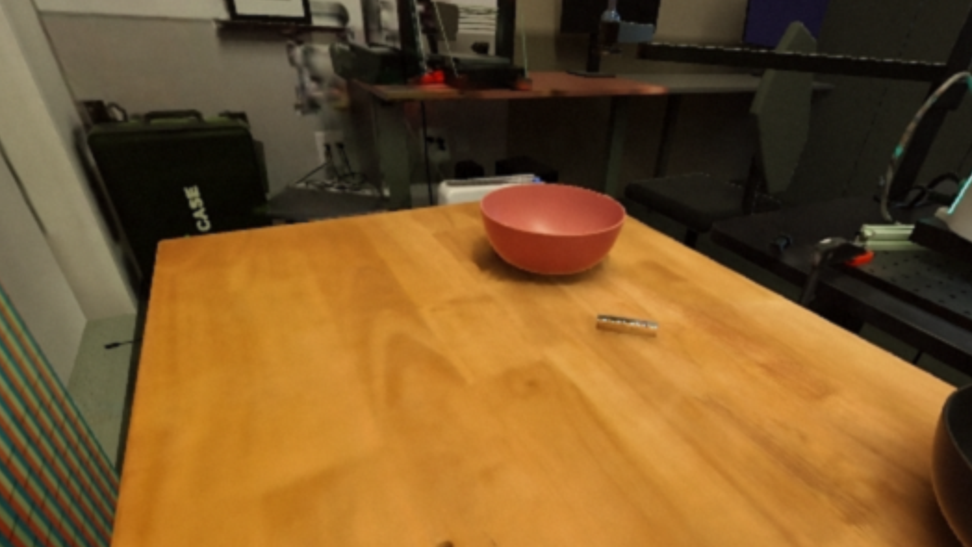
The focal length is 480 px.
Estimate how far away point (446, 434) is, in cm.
33.7
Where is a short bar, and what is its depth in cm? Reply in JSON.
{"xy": [624, 327], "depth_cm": 45.5}
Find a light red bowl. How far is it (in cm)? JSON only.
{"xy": [553, 230], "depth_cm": 63.9}
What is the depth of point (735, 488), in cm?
31.3
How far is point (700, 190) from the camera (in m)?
1.818
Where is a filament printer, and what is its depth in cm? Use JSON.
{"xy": [377, 67], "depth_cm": 165.0}
